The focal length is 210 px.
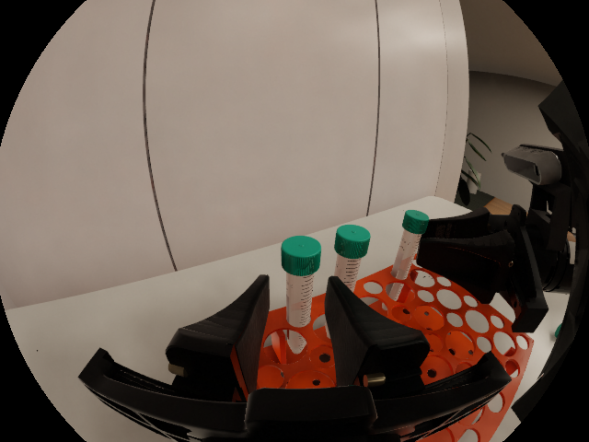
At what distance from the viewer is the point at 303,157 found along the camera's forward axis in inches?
12.99

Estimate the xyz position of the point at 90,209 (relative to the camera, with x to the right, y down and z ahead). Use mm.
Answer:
(-282, -16, 191)

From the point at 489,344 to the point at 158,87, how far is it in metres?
0.501

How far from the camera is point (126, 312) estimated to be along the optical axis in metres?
0.180

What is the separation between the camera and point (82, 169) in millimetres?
167

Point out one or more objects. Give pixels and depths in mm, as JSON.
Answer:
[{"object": "test tube", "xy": [301, 289], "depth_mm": 117}]

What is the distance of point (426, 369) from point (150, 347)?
0.265m

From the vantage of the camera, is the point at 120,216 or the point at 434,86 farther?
the point at 434,86

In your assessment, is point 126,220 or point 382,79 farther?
point 382,79

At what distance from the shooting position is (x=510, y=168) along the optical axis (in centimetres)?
12.4

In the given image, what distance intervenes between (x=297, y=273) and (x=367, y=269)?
203 millimetres

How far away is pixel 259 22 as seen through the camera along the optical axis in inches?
7.94

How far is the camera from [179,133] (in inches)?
8.88

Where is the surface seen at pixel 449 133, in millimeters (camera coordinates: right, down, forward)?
(557, -316, 560)

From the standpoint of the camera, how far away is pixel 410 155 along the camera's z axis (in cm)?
47.7

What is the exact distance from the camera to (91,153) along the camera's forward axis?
0.168 metres

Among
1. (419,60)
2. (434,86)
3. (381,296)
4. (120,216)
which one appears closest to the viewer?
(381,296)

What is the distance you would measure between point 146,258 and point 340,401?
0.334m
